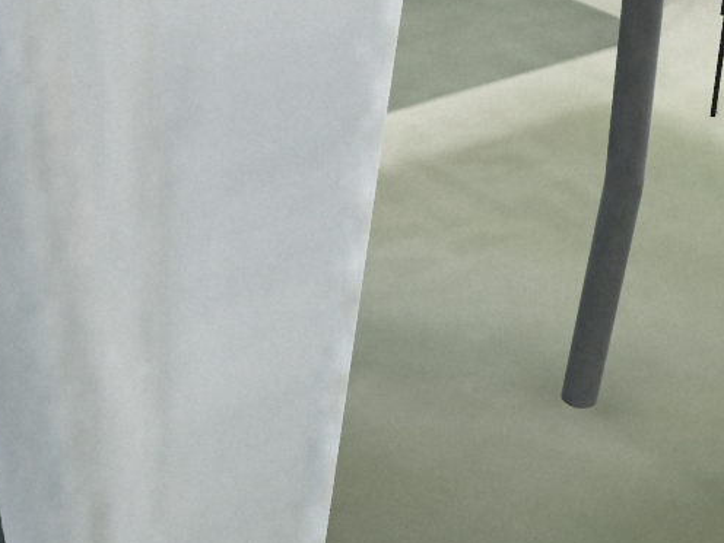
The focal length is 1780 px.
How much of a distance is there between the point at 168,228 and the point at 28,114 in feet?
0.357

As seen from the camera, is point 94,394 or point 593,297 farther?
point 593,297

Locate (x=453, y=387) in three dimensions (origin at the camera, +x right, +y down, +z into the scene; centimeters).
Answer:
(8.0, 10.1, 156.4)

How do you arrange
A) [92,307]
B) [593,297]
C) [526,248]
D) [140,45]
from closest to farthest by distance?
[140,45], [92,307], [593,297], [526,248]

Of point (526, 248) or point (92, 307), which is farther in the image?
point (526, 248)

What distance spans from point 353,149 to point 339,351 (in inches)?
6.13

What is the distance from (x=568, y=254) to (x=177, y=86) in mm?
856

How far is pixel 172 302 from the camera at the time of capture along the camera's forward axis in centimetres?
107.5

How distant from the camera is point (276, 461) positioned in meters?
1.208

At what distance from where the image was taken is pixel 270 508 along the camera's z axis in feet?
4.028

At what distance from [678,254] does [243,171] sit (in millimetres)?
833

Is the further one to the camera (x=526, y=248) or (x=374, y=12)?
(x=526, y=248)

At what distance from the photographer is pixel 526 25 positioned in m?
2.361

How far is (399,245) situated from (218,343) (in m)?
0.695

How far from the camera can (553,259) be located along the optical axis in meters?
1.781

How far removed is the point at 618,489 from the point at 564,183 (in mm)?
569

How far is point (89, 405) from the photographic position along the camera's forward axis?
3.608 feet

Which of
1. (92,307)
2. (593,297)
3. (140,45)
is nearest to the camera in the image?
(140,45)

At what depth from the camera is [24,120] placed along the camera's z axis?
0.999m

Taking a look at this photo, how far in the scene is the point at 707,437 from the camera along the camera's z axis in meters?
1.508

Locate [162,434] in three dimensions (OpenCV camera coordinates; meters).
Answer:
(-0.126, 0.103, 1.125)

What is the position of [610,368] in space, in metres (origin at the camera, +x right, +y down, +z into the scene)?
(0.222, 0.087, 1.600)

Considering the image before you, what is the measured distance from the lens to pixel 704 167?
1.984m
